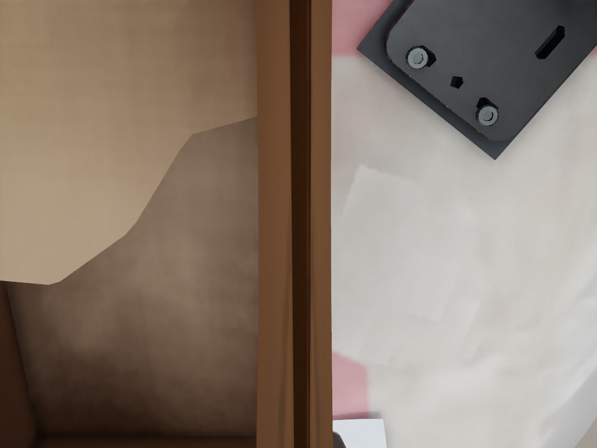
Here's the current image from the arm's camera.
In this picture, how far from the camera is the spot at pixel (469, 65)? Give it in m. 0.269 metres
Quick one: depth of the spot at pixel (467, 111)? Give it in m. 0.276 metres
If I'm looking through this camera, how far away is the spot at pixel (246, 239)? Give it in m. 0.221 metres
